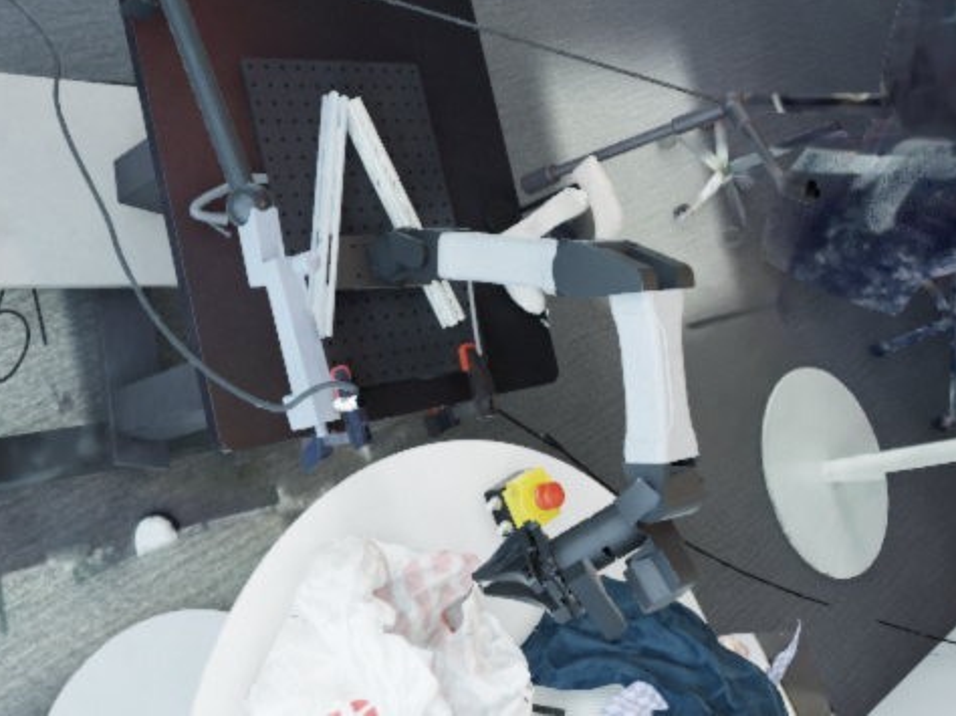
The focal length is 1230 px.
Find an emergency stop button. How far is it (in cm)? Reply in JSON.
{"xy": [507, 501], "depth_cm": 167.0}
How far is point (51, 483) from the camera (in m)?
2.19
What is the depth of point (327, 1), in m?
1.72
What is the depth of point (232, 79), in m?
1.58
